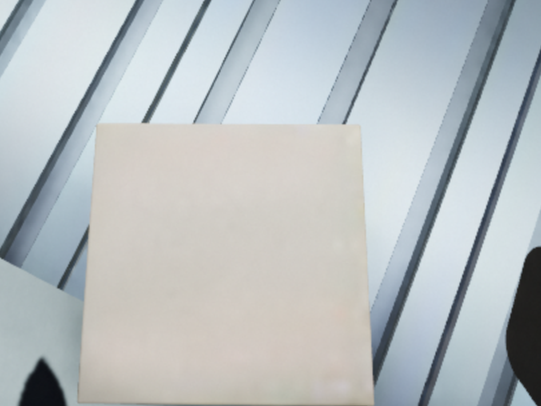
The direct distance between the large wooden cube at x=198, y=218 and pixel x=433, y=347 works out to 0.098 m.
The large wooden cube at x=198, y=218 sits 0.103 m from the camera.
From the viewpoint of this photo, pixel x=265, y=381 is 0.099 m away.
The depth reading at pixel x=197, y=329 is 0.100 m.
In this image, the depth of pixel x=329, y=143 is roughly 0.107 m.
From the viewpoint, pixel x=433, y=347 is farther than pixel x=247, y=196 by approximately 0.057 m.
